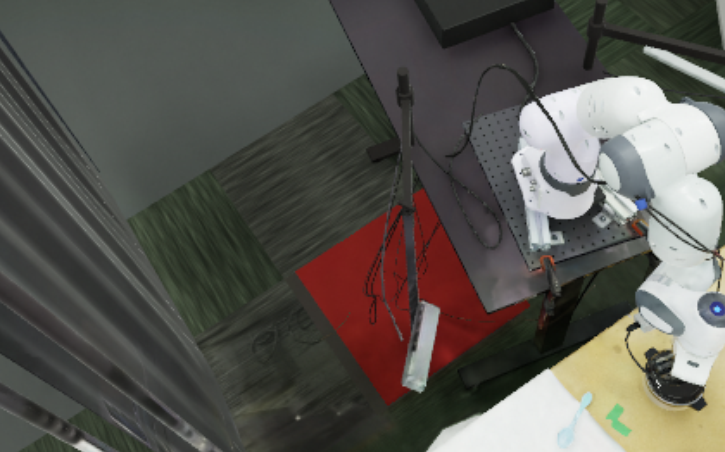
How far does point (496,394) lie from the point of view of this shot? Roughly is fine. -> 2.6 m, roughly.
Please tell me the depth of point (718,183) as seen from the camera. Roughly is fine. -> Close to 2.9 m.
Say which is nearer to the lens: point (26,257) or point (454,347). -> Point (26,257), it seems.
